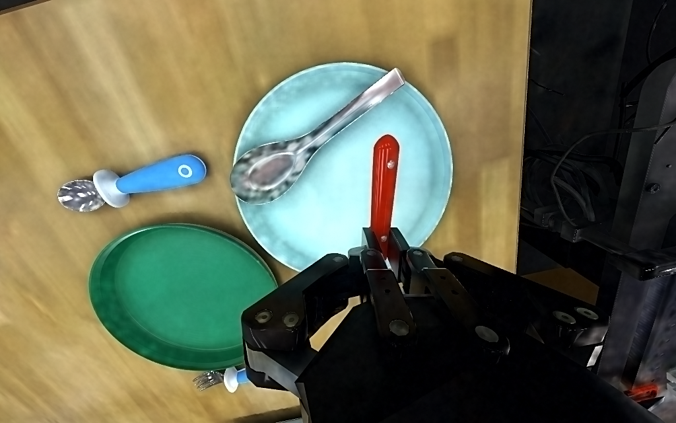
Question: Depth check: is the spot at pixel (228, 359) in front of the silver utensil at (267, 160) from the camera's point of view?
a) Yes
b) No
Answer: b)

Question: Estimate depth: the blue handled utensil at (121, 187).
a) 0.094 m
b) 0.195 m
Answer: b)

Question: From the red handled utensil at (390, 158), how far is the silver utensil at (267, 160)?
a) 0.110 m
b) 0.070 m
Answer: a)

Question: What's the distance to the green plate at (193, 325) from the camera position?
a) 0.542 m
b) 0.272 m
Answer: b)

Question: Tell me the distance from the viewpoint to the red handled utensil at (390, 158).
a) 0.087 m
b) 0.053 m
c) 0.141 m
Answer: c)

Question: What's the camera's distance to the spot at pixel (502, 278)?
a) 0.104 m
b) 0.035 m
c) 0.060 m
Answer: a)

